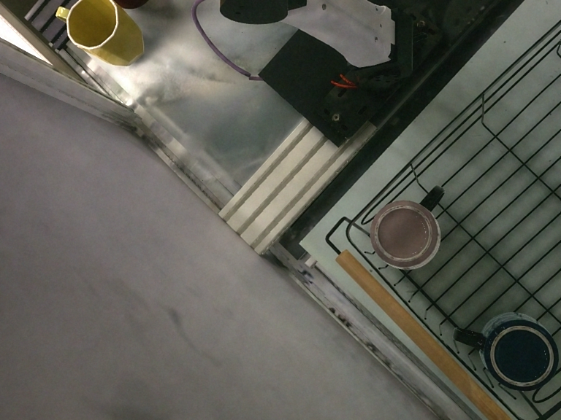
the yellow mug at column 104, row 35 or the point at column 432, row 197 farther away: the yellow mug at column 104, row 35
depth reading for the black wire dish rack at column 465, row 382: 26.2 inches
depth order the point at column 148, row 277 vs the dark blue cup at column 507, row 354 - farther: the dark blue cup at column 507, row 354
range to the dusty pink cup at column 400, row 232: 30.9 inches
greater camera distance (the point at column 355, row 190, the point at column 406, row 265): the point at column 355, row 190
